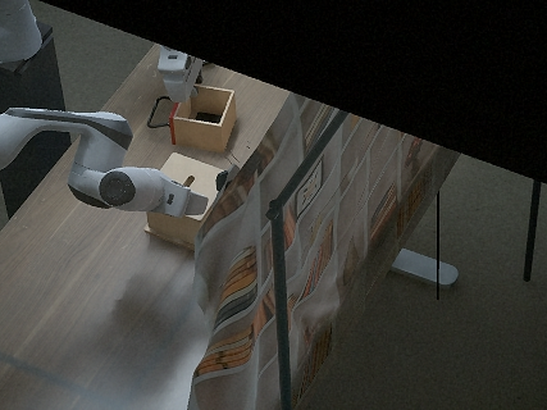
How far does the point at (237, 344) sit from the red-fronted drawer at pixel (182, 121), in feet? 3.1ft
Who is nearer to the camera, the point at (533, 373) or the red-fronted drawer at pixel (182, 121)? That would be the red-fronted drawer at pixel (182, 121).
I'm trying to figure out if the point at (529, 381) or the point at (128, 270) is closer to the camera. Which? The point at (128, 270), it seems.
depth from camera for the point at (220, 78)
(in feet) Depth: 14.3ft.
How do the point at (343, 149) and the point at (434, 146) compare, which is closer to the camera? The point at (343, 149) is closer to the camera.
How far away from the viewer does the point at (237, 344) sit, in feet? 10.9ft from the camera.
